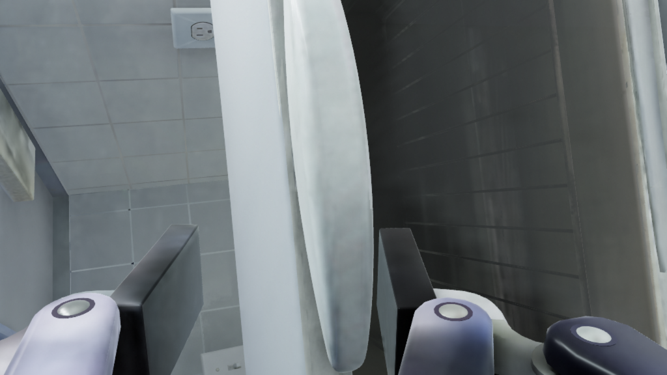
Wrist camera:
In terms of distance to the camera, between the spot at (415, 247) and the spot at (602, 355) the larger belongs to the spot at (415, 247).
The spot at (210, 260) is at a depth of 39.6 in.
Checking the spot at (10, 261) against the spot at (216, 157), the farther from the camera turns out to be the spot at (216, 157).
The spot at (126, 73) lies at roughly 28.3 in from the camera.
The camera's distance to the spot at (343, 145) comes out to 5.9 in.
The real-world distance between the spot at (343, 145) and the spot at (216, 157) is approximately 34.4 in.
